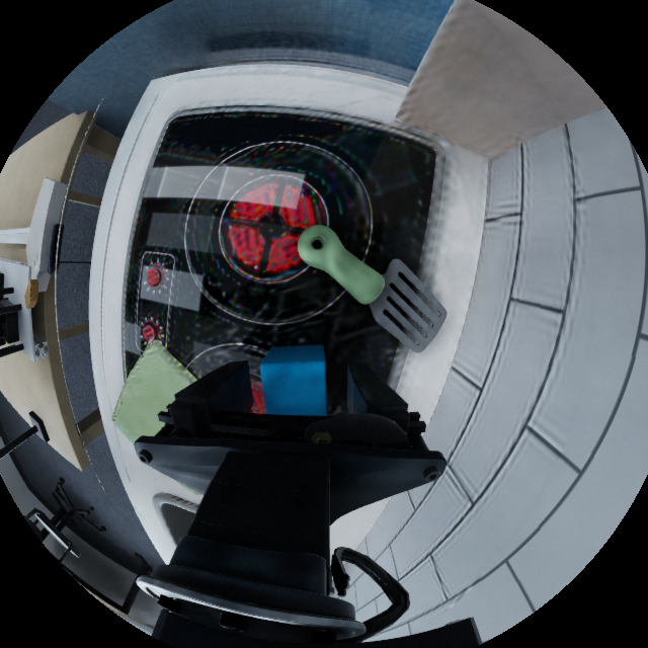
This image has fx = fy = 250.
| closer to gripper tips (the point at (415, 346), the point at (156, 387)) | The point at (415, 346) |
| claw alignment to the point at (124, 390) | Left: 13.9 cm; down: 2.3 cm |
| the point at (124, 390) approach depth from the fingertips | 1.1 cm |
